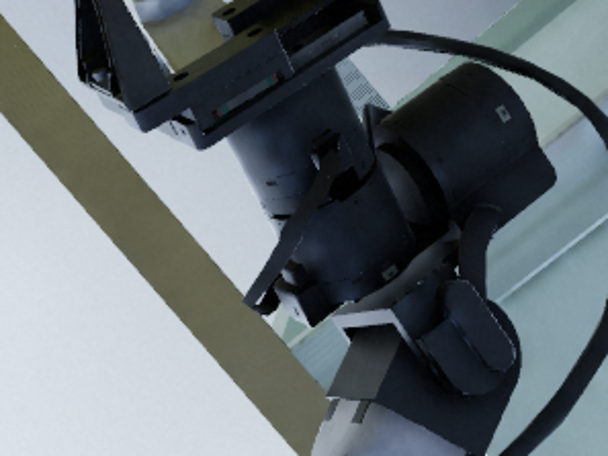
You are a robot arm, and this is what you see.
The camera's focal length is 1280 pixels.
In camera coordinates, point column 445, row 144 has a depth of 579 millimeters.
Taking depth into account, point column 553, row 367 and point column 250, row 62 are 360 millimeters apart.
Of point column 250, row 62 and point column 346, row 360, the one in front from the camera's view is point column 250, row 62.
Relative to the camera, point column 363, row 387 sits at a depth of 570 millimeters.
Point column 316, row 125 and point column 445, row 144 sit about 72 millimeters from each other.
The distance from the camera to point column 166, row 86 is 499 millimeters.
